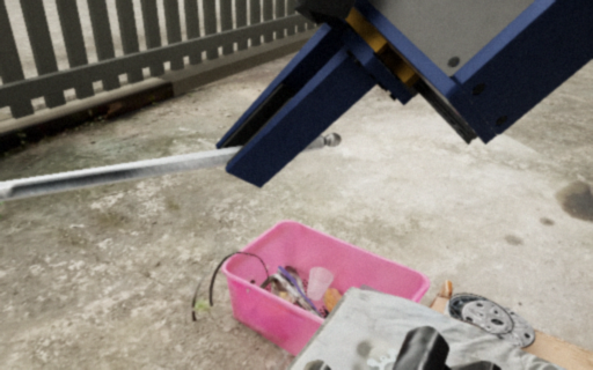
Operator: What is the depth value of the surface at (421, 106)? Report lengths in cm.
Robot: about 196 centimeters
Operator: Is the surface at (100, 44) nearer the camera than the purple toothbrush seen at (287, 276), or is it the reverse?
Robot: the purple toothbrush seen at (287, 276)
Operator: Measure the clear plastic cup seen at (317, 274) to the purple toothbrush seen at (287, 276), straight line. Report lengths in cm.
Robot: about 6 centimeters
